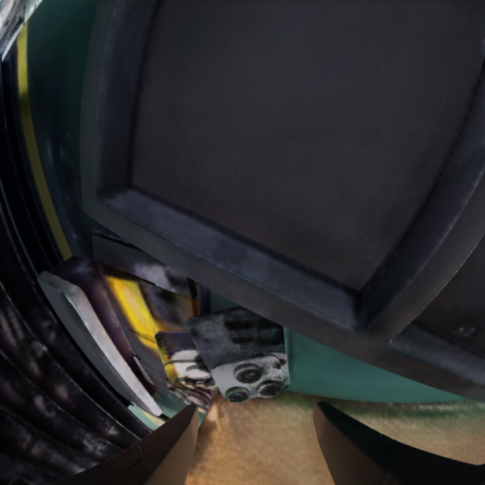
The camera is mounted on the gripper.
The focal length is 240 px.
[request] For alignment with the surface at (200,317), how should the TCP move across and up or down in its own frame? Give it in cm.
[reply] left: 2.3 centimetres, up: 4.0 centimetres
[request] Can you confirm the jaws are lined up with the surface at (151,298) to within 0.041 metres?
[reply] nope
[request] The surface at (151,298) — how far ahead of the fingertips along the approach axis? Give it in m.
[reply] about 0.028 metres
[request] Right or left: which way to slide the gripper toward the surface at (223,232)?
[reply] left
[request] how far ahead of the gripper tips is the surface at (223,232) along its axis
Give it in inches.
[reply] about 0.2 inches
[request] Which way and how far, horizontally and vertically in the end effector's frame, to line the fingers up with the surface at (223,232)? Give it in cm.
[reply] left: 1.2 centimetres, up: 7.5 centimetres
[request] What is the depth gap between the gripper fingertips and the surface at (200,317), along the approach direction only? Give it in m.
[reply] about 0.013 metres
